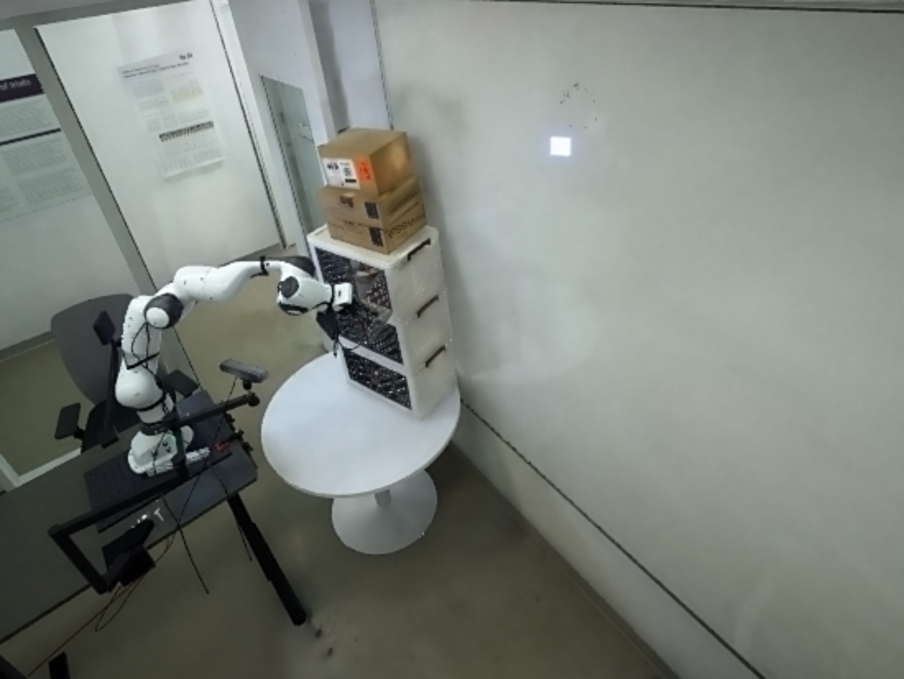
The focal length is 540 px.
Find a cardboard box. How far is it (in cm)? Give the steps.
Pixel: (357, 237)
Endpoints: (333, 238), (427, 223)
Apparent size = √((427 − 333)² + (238 − 223)²) = 95 px
True size ≈ 37.8 cm
Depth = focal length × true size ÷ apparent size = 540 × 37.8 ÷ 95 = 214.9 cm
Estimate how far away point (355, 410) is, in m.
2.47
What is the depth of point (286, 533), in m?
2.78
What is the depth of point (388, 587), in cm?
249.1
